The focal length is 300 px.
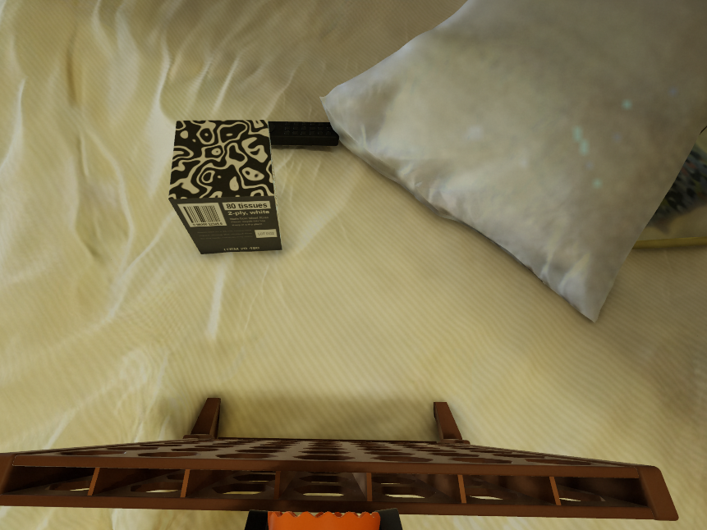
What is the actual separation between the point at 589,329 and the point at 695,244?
23.6 centimetres

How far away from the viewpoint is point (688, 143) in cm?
37.8

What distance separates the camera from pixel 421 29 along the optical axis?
2.161 ft

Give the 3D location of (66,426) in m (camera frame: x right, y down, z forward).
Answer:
(-0.284, 0.159, 0.261)

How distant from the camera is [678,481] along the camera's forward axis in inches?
12.73

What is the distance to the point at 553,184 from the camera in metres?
0.384

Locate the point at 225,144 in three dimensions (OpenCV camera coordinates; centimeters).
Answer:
(-15.8, -14.2, 35.8)

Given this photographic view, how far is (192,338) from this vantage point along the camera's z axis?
33.9 centimetres

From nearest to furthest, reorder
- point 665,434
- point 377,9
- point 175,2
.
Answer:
point 665,434 → point 175,2 → point 377,9

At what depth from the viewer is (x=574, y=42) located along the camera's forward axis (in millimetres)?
377

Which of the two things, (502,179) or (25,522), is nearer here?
(25,522)

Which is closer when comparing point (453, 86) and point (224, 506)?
point (224, 506)

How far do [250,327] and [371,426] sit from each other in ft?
0.603

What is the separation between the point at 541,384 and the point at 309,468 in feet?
1.146

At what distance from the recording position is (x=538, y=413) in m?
0.350

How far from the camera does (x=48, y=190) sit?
39.1cm

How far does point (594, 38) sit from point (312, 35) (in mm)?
465
